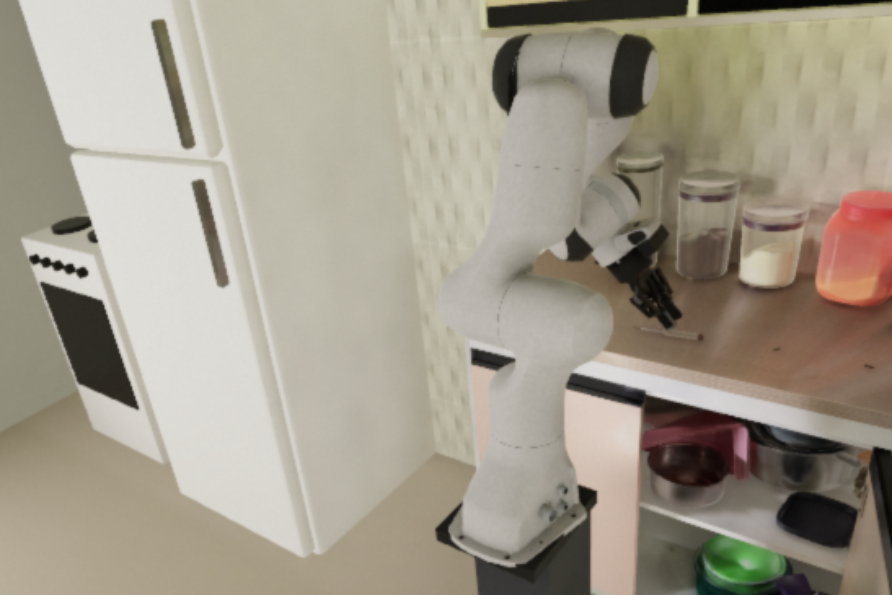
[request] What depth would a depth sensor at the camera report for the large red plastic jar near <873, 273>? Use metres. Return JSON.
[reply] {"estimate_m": 1.42}
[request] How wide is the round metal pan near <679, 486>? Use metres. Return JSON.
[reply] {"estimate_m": 0.17}
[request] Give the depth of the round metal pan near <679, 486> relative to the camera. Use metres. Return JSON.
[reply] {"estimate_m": 1.56}
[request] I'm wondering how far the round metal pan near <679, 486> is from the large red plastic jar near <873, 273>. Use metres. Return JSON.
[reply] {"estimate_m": 0.54}
